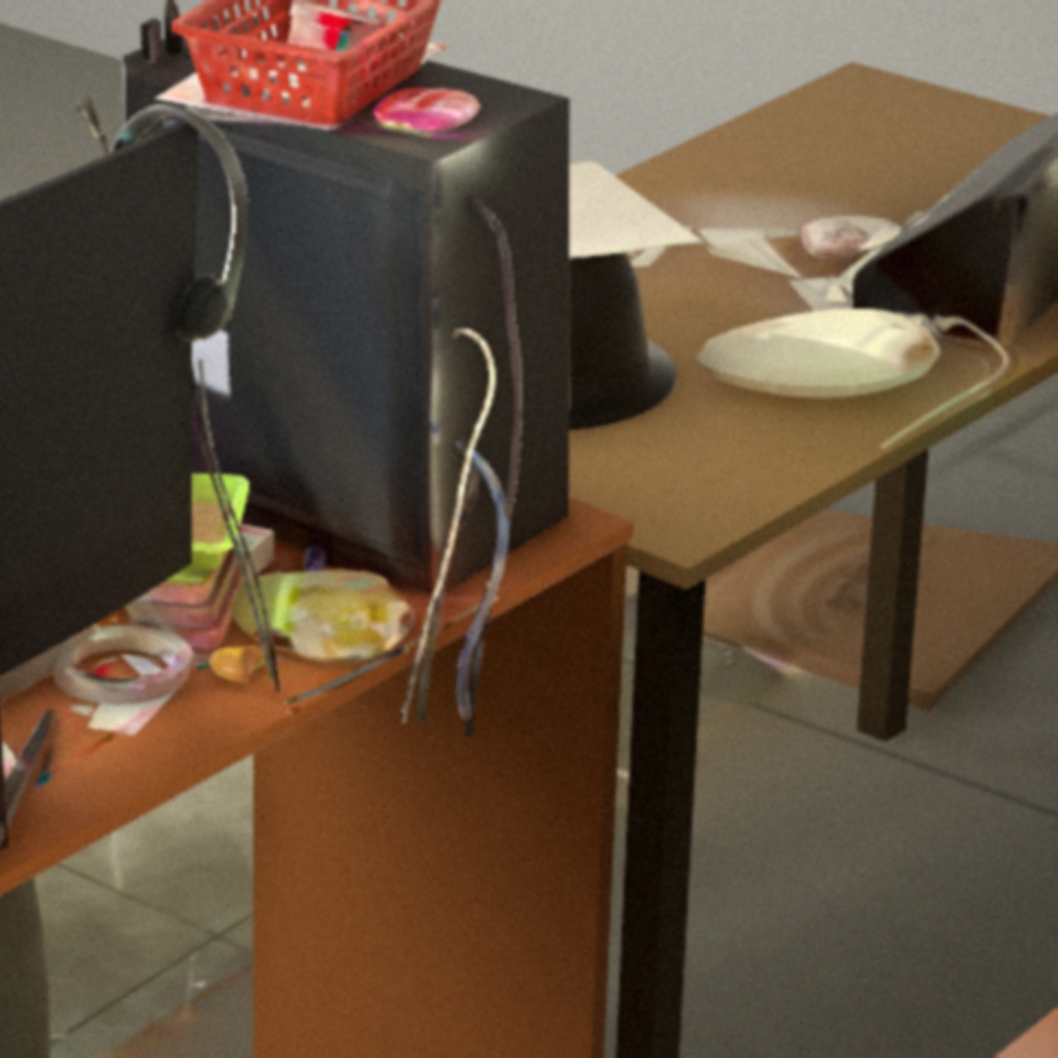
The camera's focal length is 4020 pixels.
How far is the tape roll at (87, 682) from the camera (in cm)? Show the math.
Actual size ≈ 10.0 cm
Edges: (55, 665), (191, 665)
Size in pixels = 191 - 55 = 136 px
Depth = focal length × actual size / size in pixels = 4020 × 10.0 / 136 = 295.6 cm
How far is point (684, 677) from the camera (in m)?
3.32
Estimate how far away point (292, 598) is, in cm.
304.7
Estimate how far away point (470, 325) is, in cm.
302.4
